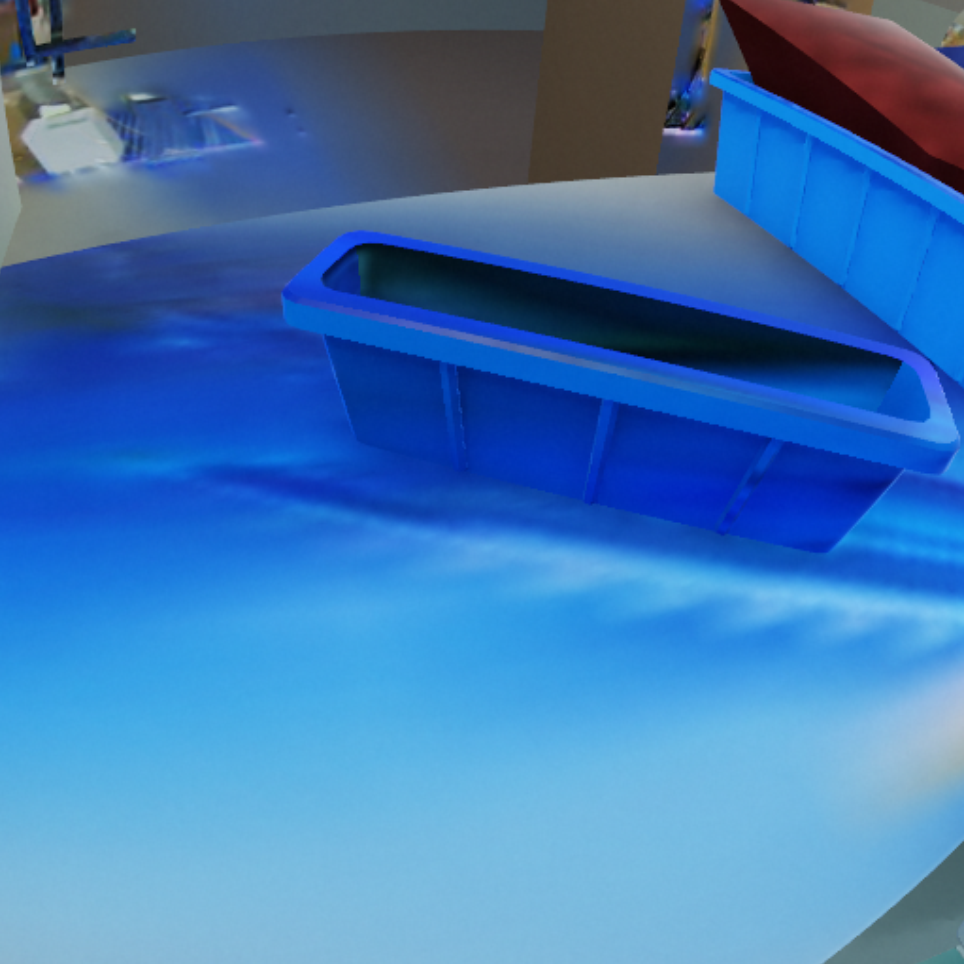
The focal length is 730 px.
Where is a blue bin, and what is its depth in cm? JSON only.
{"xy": [521, 351], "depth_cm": 13.5}
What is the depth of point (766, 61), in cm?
28.4
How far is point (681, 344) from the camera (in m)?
0.158
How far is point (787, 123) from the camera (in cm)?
27.8
